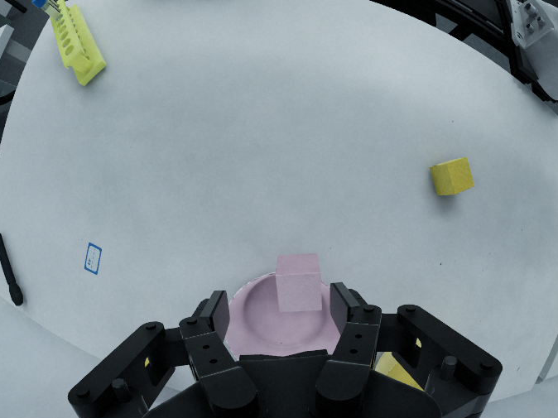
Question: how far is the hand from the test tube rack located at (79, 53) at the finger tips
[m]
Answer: 0.364 meters

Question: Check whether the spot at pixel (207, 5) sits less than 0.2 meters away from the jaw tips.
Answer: no

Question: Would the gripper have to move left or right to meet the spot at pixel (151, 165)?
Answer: left

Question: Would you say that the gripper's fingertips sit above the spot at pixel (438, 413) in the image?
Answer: yes

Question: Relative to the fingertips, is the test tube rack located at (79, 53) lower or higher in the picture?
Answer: higher

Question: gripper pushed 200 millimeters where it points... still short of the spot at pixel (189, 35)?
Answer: no

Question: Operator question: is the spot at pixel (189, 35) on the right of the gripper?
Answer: no

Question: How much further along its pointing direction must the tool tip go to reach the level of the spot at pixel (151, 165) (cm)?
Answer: 13.1 centimeters

